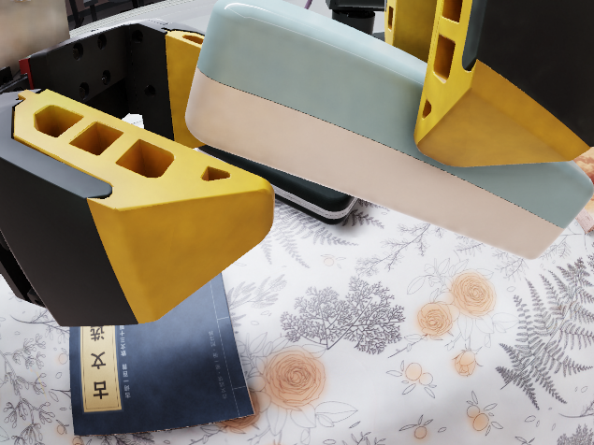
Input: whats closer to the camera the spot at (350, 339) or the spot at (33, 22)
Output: spot at (33, 22)
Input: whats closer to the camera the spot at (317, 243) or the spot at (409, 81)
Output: spot at (409, 81)
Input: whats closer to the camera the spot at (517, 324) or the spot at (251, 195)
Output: spot at (251, 195)
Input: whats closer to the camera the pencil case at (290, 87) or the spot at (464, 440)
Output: pencil case at (290, 87)
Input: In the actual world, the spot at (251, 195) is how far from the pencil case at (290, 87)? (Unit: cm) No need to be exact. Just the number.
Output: 3
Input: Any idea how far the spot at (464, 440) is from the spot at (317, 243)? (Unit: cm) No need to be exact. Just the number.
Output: 18
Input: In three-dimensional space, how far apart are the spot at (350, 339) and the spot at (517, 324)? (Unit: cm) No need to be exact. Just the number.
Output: 13
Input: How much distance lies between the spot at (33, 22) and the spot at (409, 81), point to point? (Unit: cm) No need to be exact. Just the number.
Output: 13
